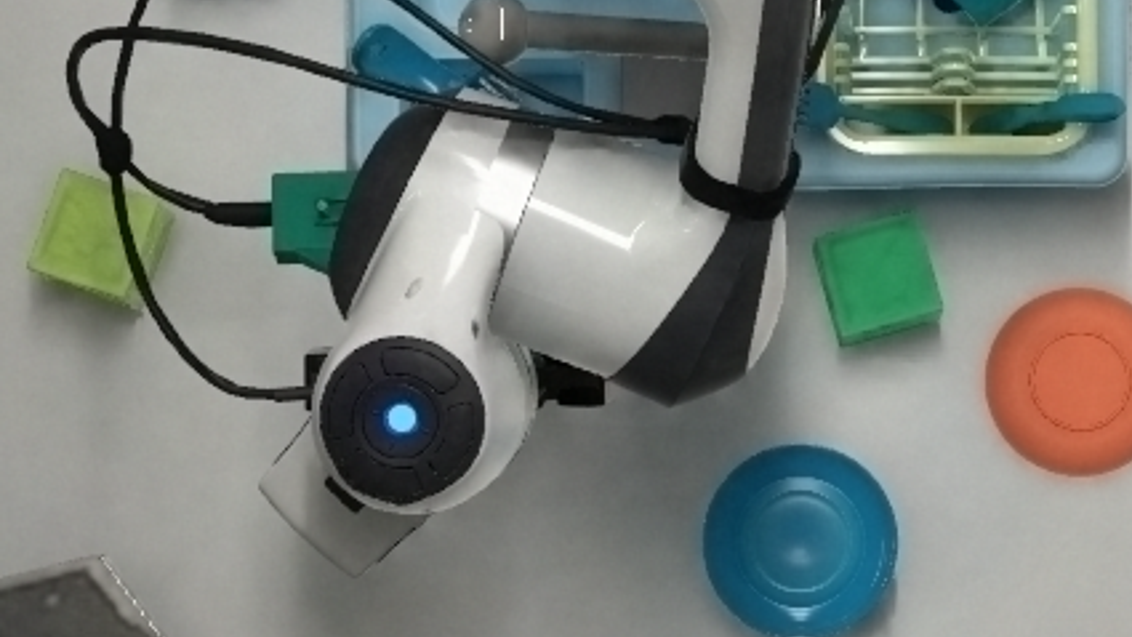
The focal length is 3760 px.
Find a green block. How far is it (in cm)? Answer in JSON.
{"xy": [885, 299], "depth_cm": 190.8}
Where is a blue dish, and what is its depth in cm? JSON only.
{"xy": [787, 534], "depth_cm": 189.7}
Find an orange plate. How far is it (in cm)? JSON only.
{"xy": [1090, 366], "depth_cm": 194.8}
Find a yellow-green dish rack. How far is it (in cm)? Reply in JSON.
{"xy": [973, 105], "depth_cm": 191.8}
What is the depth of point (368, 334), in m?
1.516
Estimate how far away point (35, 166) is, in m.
1.967
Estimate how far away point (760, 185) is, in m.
1.529
